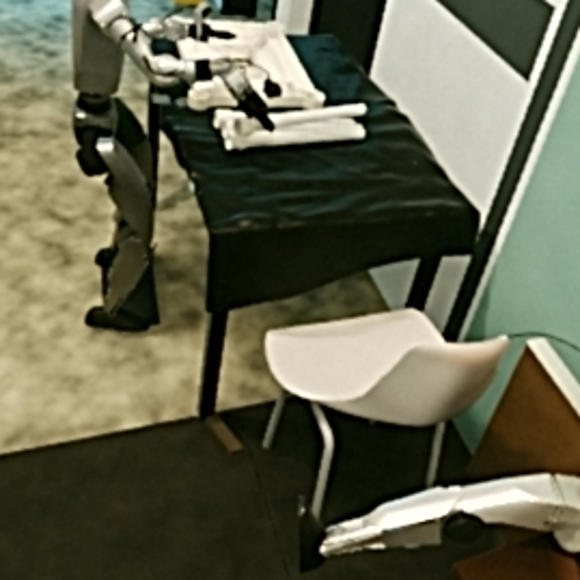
Input: Camera-to-black table cover at (272, 192) range? Measure in feet. Just the number.
Output: 6.0
Input: which of the spot at pixel (318, 434) and the spot at pixel (283, 352) does the camera see from farther away
Output: spot at pixel (318, 434)
Input: How far away from the viewer does the spot at pixel (473, 298) sit? Measure in feet. Just the number.
Output: 7.0
Input: How far is the spot at pixel (128, 89) beyond the spot at pixel (484, 89) as seen from the camera? Measure in feet. Just the number.
Output: 5.3
